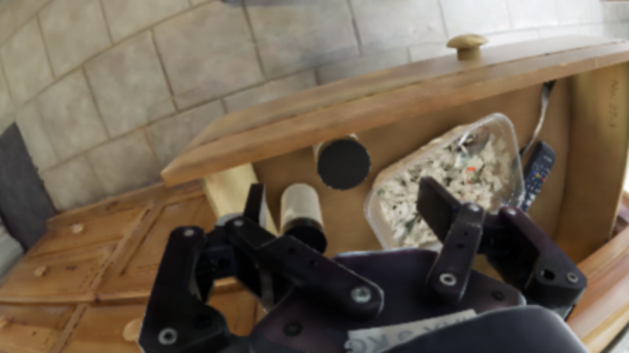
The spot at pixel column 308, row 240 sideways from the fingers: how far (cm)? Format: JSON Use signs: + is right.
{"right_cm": -1.3}
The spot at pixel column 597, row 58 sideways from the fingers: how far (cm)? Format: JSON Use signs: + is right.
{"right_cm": 24.9}
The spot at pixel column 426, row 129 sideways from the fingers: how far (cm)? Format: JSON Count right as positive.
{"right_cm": 13.0}
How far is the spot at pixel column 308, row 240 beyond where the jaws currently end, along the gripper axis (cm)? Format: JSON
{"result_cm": 6.7}
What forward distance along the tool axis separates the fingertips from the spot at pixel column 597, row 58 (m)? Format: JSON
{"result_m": 0.018}
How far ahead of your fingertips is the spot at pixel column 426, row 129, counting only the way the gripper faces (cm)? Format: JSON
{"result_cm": 15.5}
